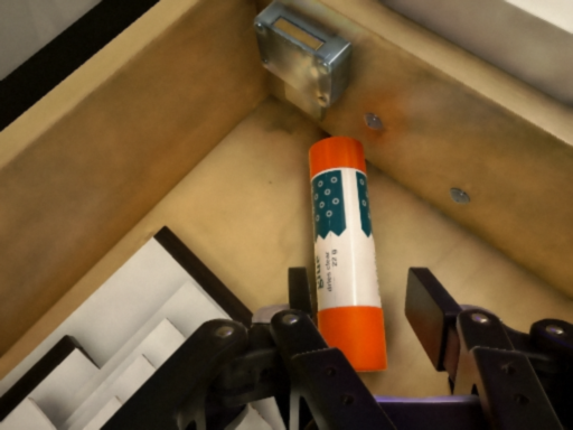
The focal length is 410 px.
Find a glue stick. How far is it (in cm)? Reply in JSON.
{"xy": [341, 287], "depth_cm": 16.7}
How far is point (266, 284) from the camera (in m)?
0.20
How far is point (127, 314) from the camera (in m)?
0.19
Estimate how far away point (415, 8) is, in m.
0.14
